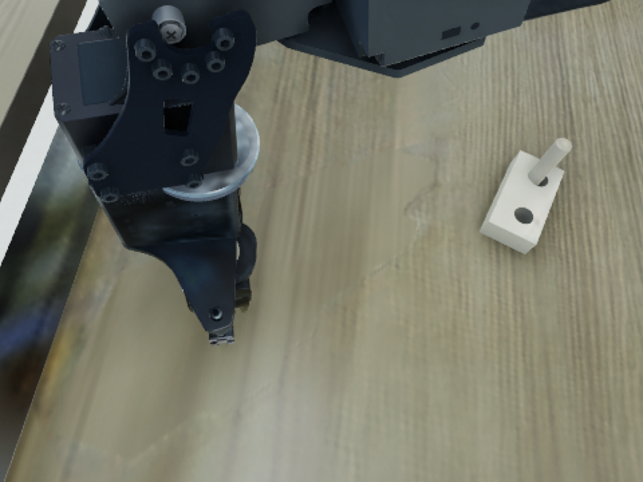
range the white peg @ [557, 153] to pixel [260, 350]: 198 millimetres
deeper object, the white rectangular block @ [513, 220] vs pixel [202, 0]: the white rectangular block @ [513, 220]
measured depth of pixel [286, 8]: 111 millimetres
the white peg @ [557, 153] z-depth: 293 millimetres
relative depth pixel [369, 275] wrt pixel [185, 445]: 50 millimetres
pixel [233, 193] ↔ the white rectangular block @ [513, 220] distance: 196 millimetres
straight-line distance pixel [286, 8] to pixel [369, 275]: 203 millimetres
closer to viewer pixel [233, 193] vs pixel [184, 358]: pixel [233, 193]
